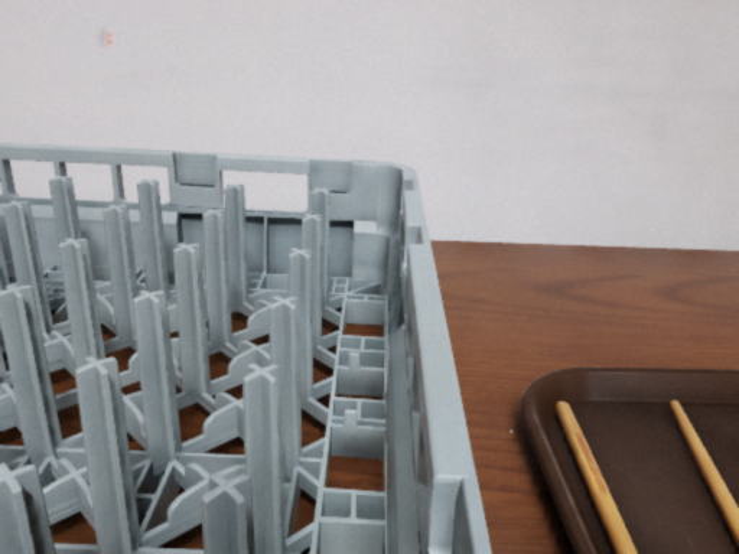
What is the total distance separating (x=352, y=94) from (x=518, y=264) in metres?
0.20

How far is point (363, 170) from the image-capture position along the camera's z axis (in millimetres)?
448

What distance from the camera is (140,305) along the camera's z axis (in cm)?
25.3

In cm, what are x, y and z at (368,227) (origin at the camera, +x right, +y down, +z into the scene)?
(-0.1, -3.5, 46.1)

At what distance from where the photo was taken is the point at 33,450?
0.924ft

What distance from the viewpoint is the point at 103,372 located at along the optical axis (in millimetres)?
204

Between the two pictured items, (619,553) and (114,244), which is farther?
(114,244)

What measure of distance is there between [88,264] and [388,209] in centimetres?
21.0

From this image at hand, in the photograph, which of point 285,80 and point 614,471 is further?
point 285,80

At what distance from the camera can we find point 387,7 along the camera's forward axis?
532mm

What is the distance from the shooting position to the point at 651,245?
2.027 ft

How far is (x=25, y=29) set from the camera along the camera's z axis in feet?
1.75

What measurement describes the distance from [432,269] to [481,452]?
0.11 meters

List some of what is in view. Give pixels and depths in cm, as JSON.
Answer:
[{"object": "grey dishwasher rack", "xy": [289, 292], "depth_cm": 30.7}, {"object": "wooden chopstick", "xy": [622, 546], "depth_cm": 25.7}]

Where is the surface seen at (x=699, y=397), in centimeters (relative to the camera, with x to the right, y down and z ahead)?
(18.4, 6.7, 36.5)

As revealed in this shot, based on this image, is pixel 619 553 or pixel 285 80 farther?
pixel 285 80

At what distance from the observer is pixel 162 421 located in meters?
0.28

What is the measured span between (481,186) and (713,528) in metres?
0.37
